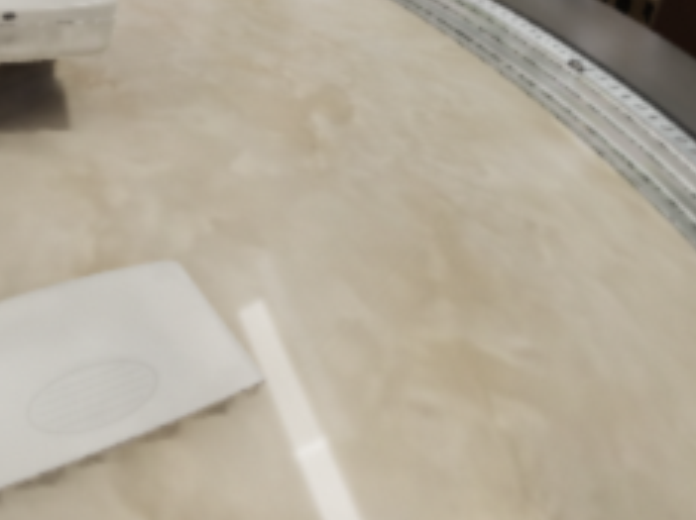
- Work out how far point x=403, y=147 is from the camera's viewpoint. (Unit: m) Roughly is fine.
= 0.15
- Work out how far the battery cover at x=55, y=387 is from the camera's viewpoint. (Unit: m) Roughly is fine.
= 0.07
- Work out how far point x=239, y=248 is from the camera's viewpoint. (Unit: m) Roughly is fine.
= 0.10
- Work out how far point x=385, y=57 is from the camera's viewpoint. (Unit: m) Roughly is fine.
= 0.21
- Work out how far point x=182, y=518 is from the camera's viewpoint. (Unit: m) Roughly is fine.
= 0.06
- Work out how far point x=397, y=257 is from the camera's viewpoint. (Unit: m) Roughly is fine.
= 0.11
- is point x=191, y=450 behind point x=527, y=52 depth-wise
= no
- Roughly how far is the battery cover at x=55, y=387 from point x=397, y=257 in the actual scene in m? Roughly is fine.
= 0.07
